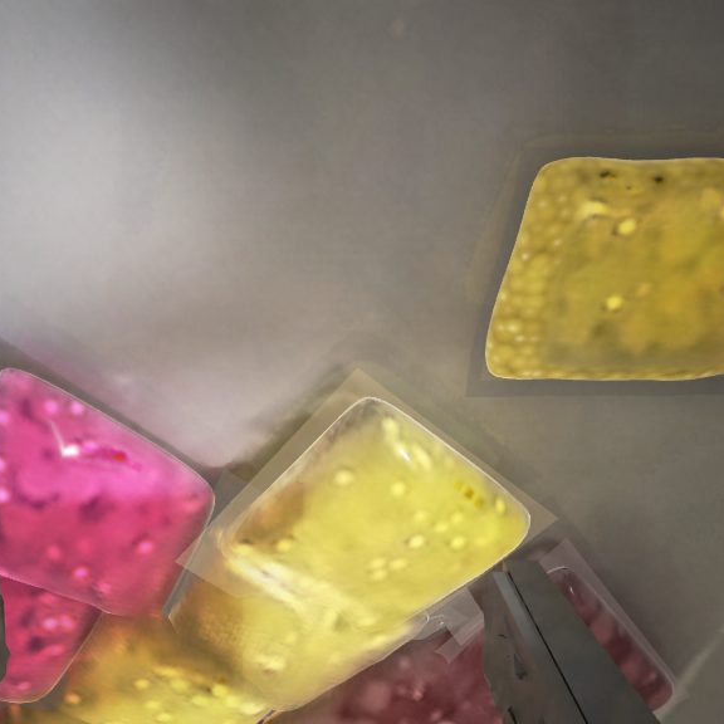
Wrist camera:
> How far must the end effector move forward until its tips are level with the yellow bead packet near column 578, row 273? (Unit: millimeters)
About 38 millimeters, forward only.
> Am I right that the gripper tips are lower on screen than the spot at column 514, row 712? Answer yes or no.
No.
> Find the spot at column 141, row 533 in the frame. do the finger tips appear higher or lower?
In the frame, the finger tips appear lower than the spot at column 141, row 533.
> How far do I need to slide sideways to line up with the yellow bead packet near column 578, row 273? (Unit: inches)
2 inches right or so.
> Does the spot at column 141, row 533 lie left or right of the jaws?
Hmm, left.
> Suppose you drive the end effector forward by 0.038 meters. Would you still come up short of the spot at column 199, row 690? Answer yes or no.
Yes.
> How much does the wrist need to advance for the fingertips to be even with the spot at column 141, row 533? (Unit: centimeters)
Something like 6 centimeters.
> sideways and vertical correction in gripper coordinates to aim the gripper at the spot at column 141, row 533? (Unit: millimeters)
The gripper should go 22 millimeters left and 16 millimeters down.
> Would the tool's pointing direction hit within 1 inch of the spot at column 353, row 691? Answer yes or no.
No.
